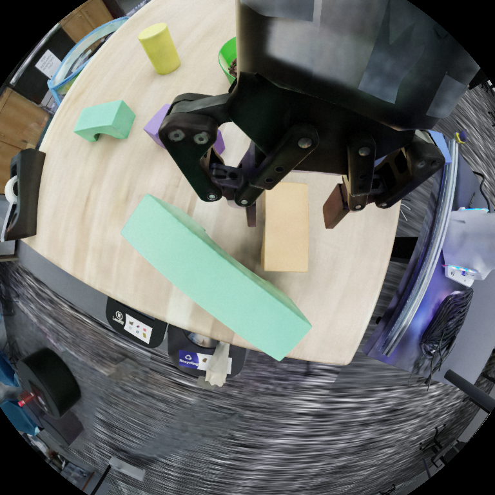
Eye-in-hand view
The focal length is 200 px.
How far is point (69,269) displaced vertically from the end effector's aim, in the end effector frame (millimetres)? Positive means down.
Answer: 40
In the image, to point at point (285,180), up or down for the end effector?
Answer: up
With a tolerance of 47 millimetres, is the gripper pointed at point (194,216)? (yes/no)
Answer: No
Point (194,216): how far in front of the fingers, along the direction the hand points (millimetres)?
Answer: 31
